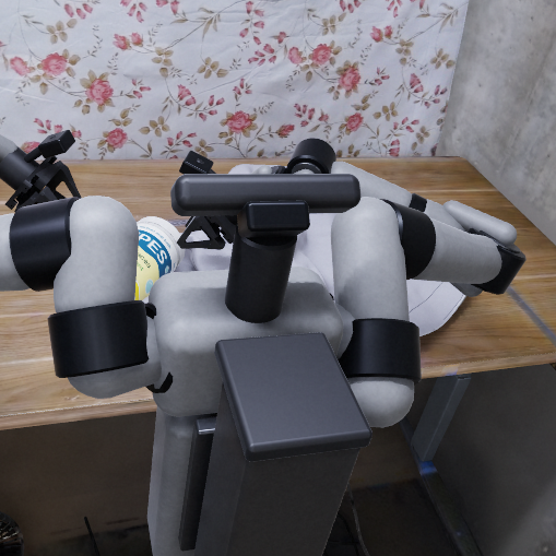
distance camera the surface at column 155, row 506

846 mm.

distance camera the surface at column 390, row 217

774 mm.

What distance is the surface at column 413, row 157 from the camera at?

1819 mm.

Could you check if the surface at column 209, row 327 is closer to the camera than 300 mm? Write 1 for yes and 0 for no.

0

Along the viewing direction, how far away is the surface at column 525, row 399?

1696 mm.

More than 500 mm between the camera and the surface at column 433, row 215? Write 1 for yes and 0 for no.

1

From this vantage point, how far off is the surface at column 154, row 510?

857 mm.

